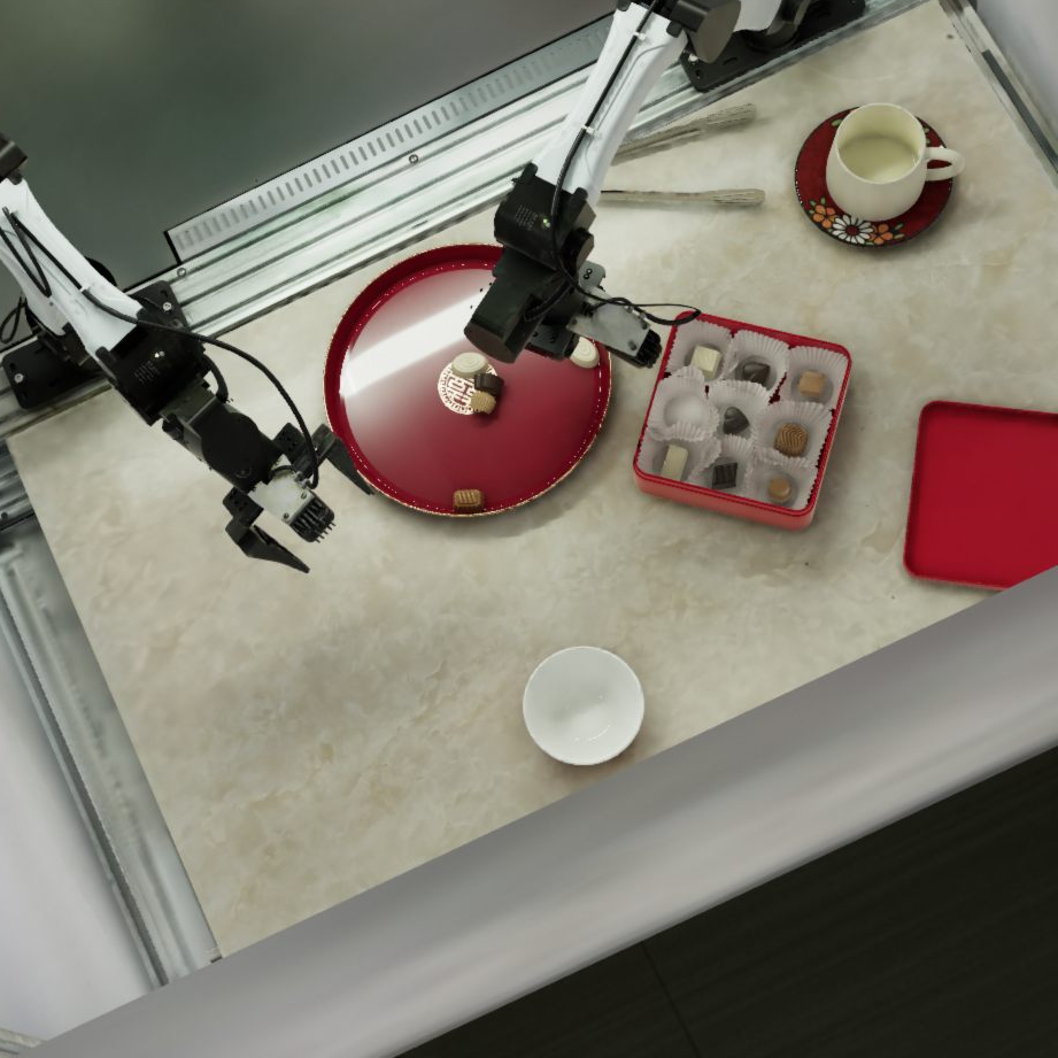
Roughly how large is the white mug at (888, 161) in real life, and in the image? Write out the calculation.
Actual size ≈ 11.8 cm
Edges: (846, 212), (920, 124)
Apparent size = √((920 − 846)² + (212 − 124)²) = 115 px
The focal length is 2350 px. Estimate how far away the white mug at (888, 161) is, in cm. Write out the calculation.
Distance = focal length × actual size / apparent size = 2350 × 11.8 / 115 = 241.1 cm
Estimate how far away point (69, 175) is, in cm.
260.1
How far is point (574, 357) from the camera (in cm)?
243.5
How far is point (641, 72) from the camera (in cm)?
210.0
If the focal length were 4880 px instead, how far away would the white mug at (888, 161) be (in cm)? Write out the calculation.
Distance = focal length × actual size / apparent size = 4880 × 11.8 / 115 = 500.7 cm
